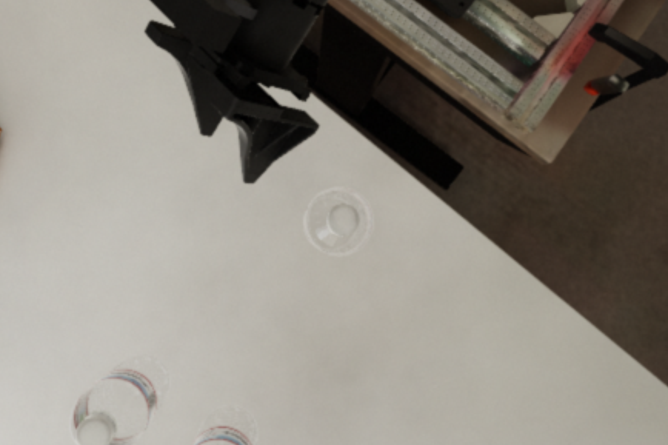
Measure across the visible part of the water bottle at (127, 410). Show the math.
True span ~ 6.1 cm
Edge pixels: (97, 380), (145, 429)
Span in the image = sqrt((145 - 97)**2 + (429 - 380)**2) = 69 px
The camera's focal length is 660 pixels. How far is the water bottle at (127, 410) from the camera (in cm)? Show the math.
Depth = focal length * true span / span in the image = 660 * 6.1 / 69 = 58.3 cm
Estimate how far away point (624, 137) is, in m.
1.588
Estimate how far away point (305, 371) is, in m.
0.743
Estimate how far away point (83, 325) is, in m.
0.726
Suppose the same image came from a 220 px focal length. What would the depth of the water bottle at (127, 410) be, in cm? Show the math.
Depth = focal length * true span / span in the image = 220 * 6.1 / 69 = 19.4 cm
